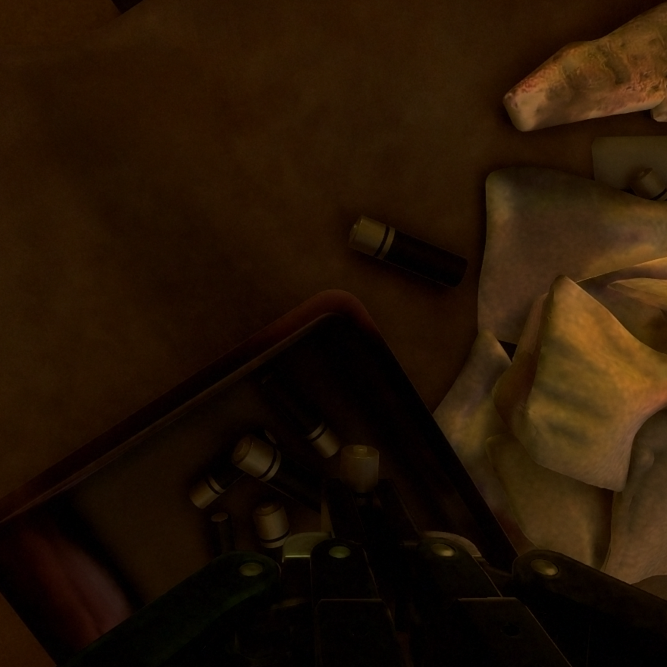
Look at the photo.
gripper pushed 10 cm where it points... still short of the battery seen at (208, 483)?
no
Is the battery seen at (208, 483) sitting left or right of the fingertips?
left
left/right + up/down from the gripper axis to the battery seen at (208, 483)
5.0 cm to the left, 2.8 cm down
